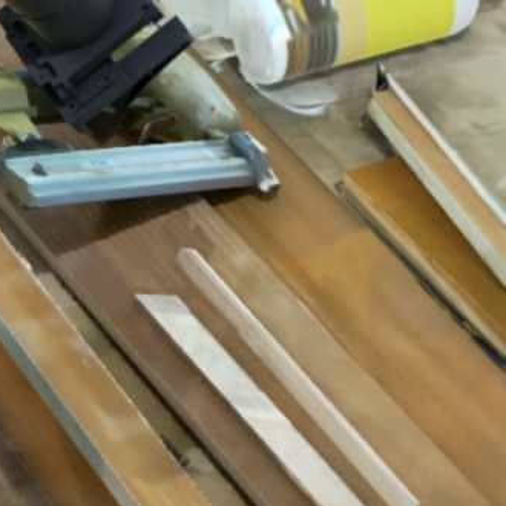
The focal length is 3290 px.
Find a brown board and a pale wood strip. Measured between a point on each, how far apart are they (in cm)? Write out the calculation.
Brown board: pixel (371, 186), depth ≈ 228.4 cm
Pale wood strip: pixel (216, 365), depth ≈ 210.7 cm
Offset across the image ≈ 17.4 cm
Depth offset = 228.4 - 210.7 = 17.7 cm
Total distance = sqrt(offset across the image^2 + depth offset^2) = sqrt(17.4^2 + 17.7^2) = 24.8 cm
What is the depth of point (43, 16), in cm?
213.6
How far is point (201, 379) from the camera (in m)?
2.113
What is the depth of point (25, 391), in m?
2.065
